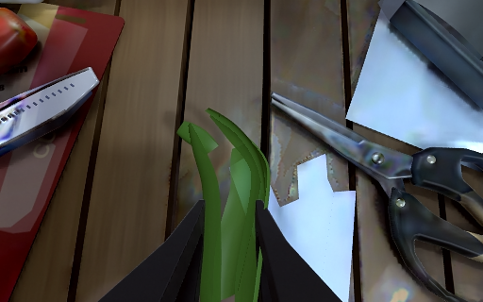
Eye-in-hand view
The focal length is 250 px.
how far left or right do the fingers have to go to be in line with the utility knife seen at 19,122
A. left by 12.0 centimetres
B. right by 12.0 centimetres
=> A
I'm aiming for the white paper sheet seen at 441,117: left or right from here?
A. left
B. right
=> B
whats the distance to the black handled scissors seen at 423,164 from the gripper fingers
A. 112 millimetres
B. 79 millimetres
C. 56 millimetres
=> A
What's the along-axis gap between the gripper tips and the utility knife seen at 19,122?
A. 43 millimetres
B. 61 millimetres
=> A
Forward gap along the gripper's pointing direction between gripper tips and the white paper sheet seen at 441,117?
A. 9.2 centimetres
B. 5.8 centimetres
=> B
